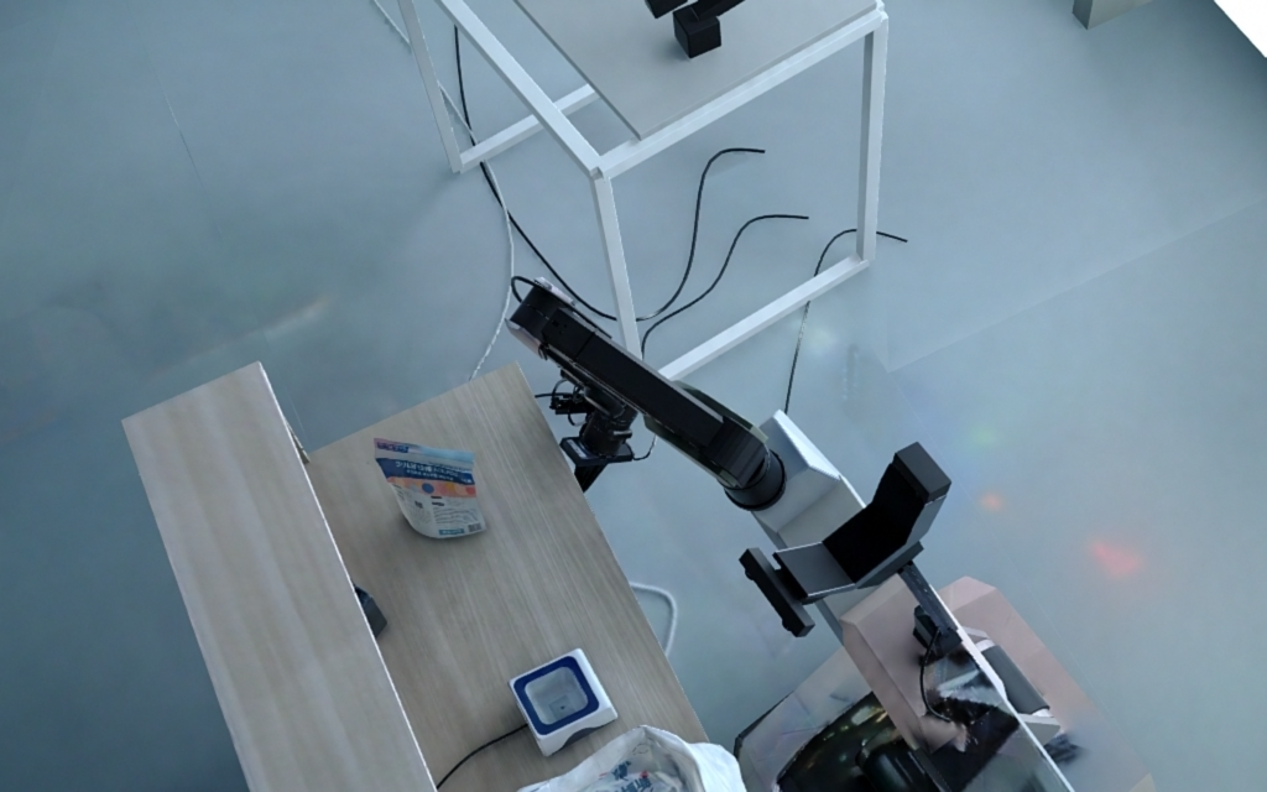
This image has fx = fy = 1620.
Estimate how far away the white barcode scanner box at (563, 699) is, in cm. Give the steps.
True span ≈ 10.9 cm
Endpoints: (525, 720), (599, 681)
Span in the image = √((599 − 525)² + (720 − 681)²) = 84 px
Distance = focal length × true span ÷ span in the image = 1620 × 10.9 ÷ 84 = 210.2 cm
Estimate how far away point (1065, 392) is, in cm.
314.4
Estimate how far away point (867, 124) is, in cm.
292.5
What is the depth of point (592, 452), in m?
2.349
